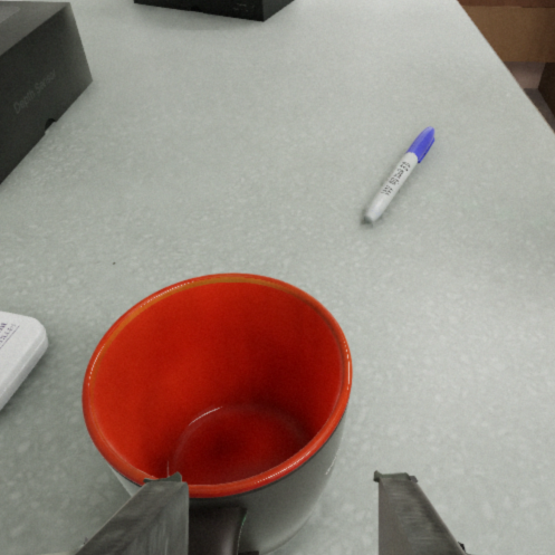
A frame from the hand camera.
The white marker at pixel column 371, row 217 sits 35.4 cm from the camera.
In this photo, of the surface at column 341, row 362 and the surface at column 213, row 192, the one closer to the camera is the surface at column 341, row 362.
The surface at column 376, row 423 sits 25.0 cm from the camera.
Relative to the camera, the surface at column 363, row 130 sits at a depth of 45.8 cm.
The z-distance from the camera to the surface at column 3, row 256 is 35.4 cm.
The white marker at pixel column 371, row 217 lies at a distance from the surface at column 360, row 385 of about 13.2 cm.
From the viewpoint of this photo, the surface at column 45, row 89 is 46.6 cm away.
From the lens, the surface at column 360, row 385 is about 26.6 cm away.
